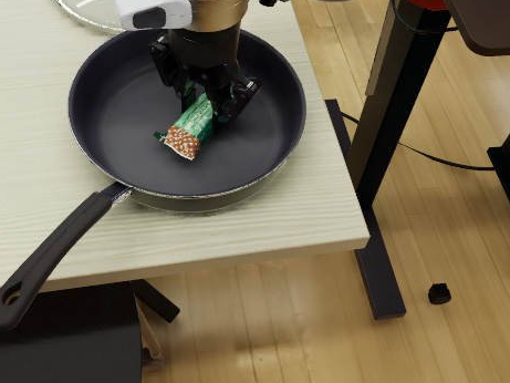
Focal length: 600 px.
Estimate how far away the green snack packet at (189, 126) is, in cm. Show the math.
Real size ≈ 4.5 cm
Opposite edges: (180, 115), (204, 143)
Size in the image = √((204 - 180)² + (143 - 115)²) = 37 px
Depth = focal length · real size / size in the image = 600 · 4.5 / 37 = 73.0 cm
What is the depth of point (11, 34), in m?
0.835
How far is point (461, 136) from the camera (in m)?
1.722
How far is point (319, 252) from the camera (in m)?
0.696
